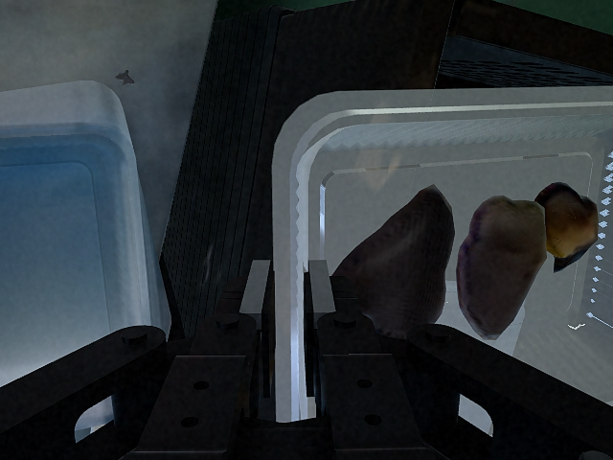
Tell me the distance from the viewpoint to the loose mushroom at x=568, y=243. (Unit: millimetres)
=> About 212 mm.
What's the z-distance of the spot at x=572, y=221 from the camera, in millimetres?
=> Close to 211 mm.
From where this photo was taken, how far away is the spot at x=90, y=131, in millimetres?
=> I'd estimate 274 mm.
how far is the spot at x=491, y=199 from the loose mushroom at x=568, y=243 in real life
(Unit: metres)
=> Straight line: 0.037 m.
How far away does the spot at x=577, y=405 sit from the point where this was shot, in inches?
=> That's 3.5 in.
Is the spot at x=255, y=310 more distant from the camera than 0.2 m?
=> no
